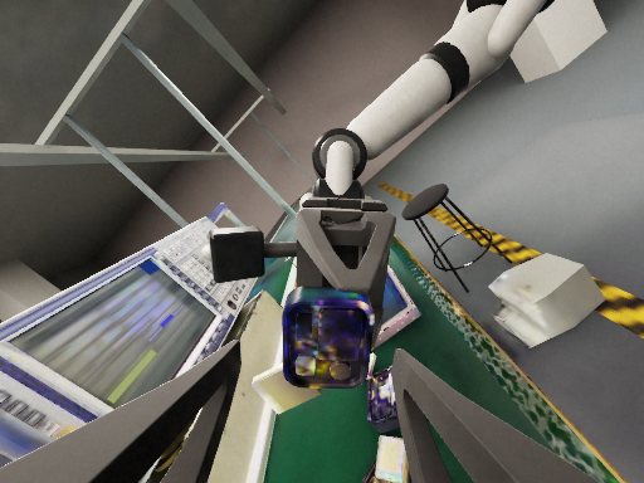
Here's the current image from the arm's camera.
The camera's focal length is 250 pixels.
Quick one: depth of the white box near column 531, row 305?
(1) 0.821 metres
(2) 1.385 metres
1

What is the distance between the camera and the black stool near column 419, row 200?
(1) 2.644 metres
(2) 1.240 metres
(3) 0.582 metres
2

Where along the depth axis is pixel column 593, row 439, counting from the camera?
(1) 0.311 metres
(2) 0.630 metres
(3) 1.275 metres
2

